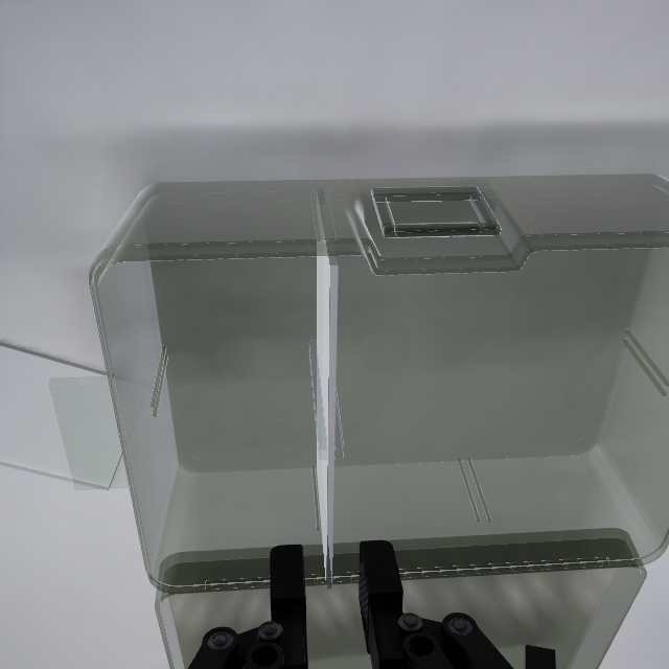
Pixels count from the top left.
The long clear divider near (328, 371) sits 0.171 m from the camera.
In this image, the depth of point (302, 629) is roughly 0.154 m.
As the crow flies, the long clear divider near (328, 371) to point (444, 652) is 0.065 m.
The distance of point (215, 660) from point (494, 652) is about 0.055 m.
Straight-line distance, point (376, 636) to point (302, 629): 0.016 m.
